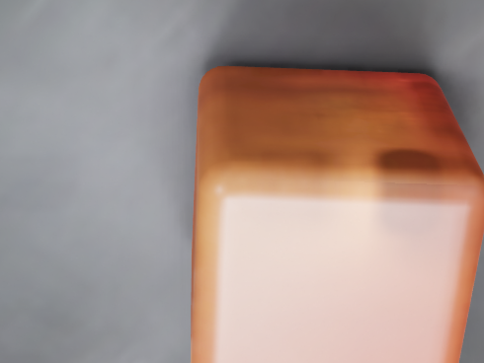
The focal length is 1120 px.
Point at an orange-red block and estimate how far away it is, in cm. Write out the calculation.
Location: (386, 171)
Opposite edges: (192, 232), (481, 243)
Size in the image = sqrt((481 - 192)**2 + (243 - 232)**2) = 289 px
Physical size ~ 4.7 cm
Distance = focal length * physical size / size in the image = 1120 * 4.7 / 289 = 18.2 cm
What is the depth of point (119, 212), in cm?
23.7
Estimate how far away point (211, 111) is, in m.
0.20
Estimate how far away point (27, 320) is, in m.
0.25
